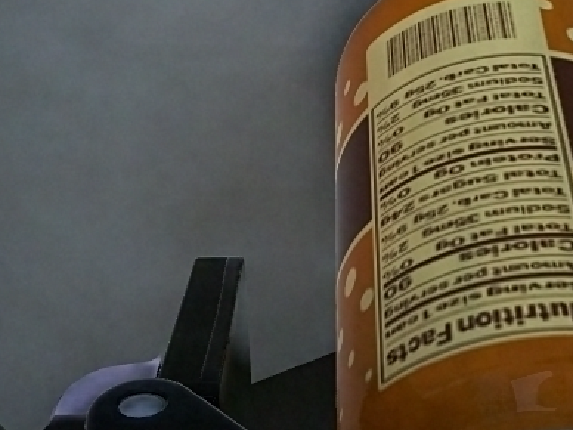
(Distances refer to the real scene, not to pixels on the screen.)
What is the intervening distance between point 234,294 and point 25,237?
4.93 inches

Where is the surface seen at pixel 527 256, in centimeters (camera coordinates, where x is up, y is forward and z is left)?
(-0.5, 14.5, -3.1)

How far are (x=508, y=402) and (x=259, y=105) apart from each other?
0.109 meters

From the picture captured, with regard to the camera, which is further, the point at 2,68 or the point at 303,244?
the point at 303,244

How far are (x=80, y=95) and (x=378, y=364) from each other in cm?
10.5

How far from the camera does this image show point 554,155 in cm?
15.8

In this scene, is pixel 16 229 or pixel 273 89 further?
pixel 16 229

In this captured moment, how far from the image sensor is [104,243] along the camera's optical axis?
0.847 ft

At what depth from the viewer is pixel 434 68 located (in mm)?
177

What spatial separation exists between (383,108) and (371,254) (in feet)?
0.095

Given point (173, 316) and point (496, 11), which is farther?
point (173, 316)

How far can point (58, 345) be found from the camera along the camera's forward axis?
0.938ft

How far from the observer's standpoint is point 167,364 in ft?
0.425

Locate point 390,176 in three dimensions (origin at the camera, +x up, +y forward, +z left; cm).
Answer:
(0.6, 16.8, -1.6)

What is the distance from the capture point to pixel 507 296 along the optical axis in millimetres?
141

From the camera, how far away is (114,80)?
224 mm

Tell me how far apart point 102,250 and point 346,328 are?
0.110 m

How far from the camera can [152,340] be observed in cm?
28.4

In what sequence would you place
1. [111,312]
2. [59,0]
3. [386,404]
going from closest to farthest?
[386,404] → [59,0] → [111,312]

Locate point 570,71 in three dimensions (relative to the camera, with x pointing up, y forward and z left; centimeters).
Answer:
(2.2, 17.2, -4.4)

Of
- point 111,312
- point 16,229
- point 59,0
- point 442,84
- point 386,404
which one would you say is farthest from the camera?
point 111,312

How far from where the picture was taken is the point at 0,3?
0.211 metres

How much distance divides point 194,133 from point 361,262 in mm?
79
